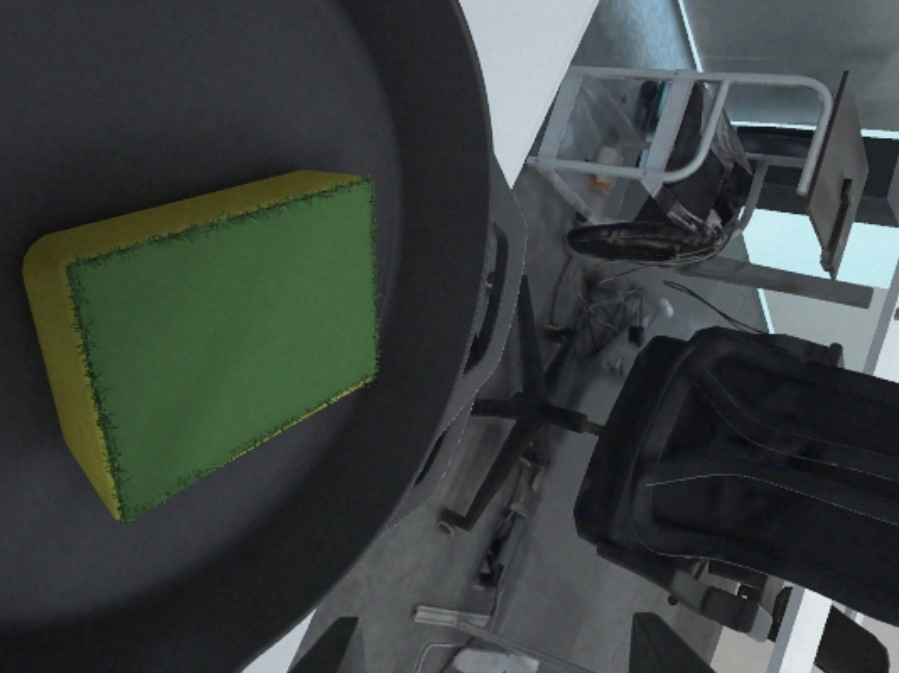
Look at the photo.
fingers -> point column 127, row 206: lateral, vertical, depth?

0.090 m left; 0.036 m up; 0.107 m forward.

How much more forward travel do the fingers need to be level with the yellow green sponge?

0.100 m.

Does the yellow green sponge sit on the left-hand side of the gripper in this picture? (yes/no)

Yes.

